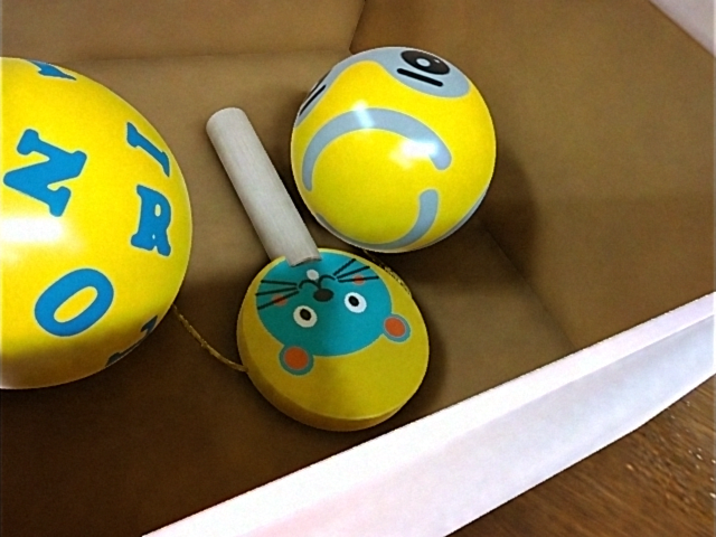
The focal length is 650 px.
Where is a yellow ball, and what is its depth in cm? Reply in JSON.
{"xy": [385, 137], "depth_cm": 16.0}
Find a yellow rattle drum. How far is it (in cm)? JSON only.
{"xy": [342, 371], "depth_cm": 16.1}
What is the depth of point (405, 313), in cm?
17.8
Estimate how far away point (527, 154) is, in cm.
20.3
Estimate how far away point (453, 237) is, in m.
0.22
